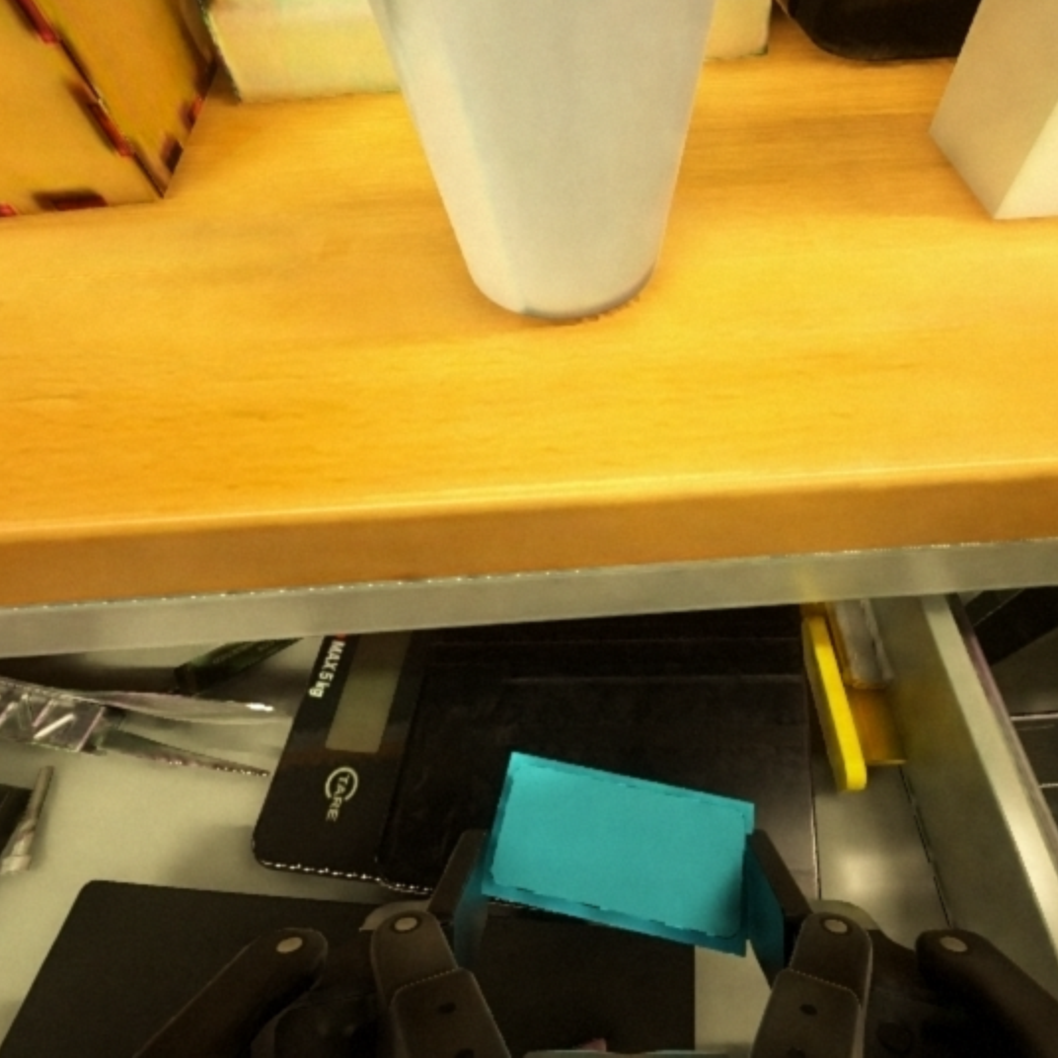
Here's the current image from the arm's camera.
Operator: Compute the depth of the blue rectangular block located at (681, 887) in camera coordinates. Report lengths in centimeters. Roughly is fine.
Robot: 14 cm
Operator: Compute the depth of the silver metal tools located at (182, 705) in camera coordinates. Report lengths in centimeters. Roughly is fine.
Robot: 23 cm
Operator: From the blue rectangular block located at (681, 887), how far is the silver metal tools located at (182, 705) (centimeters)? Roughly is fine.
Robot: 20 cm
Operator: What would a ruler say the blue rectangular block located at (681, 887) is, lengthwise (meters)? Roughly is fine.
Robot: 0.06 m
